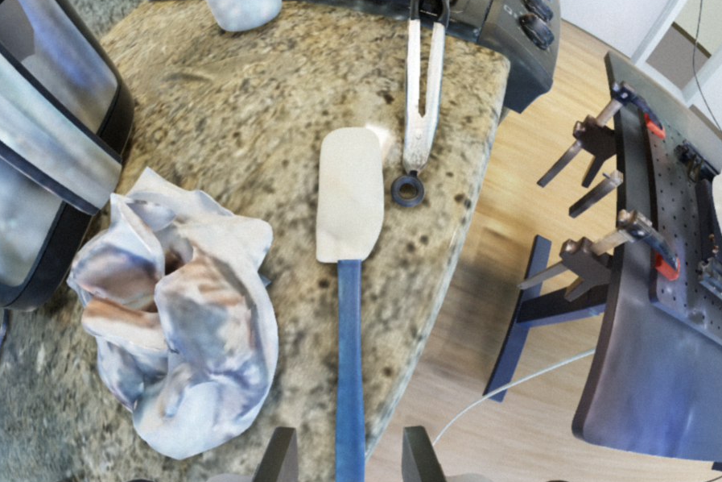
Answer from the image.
Counting only the direction the gripper points, the silicone scraper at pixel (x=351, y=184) is ahead of the jaw tips by 10.0 cm.
To face the stove control knob at pixel (x=538, y=31) head-on, the hand should translate 22.5 cm right and 33.6 cm up.
The crumpled patterned cloth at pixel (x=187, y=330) is located 8.0 cm from the end effector's fingertips.
For alignment with the spot at (x=457, y=15), the direction of travel is right.
